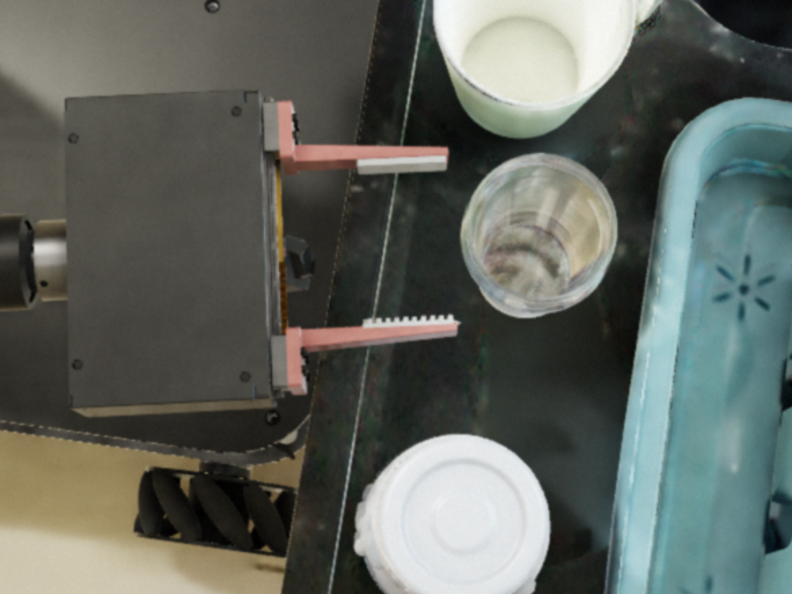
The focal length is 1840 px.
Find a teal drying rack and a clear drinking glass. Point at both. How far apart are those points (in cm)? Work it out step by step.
Teal drying rack: pixel (758, 158), depth ≈ 92.6 cm
Clear drinking glass: pixel (508, 248), depth ≈ 93.4 cm
Offset across the image ≈ 13.3 cm
Depth offset = 93.4 − 92.6 = 0.8 cm
Straight-line distance = √(offset across the image² + depth offset²) = √(13.3² + 0.8²) = 13.3 cm
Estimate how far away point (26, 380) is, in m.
1.500
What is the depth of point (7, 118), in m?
1.534
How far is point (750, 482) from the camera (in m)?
0.914
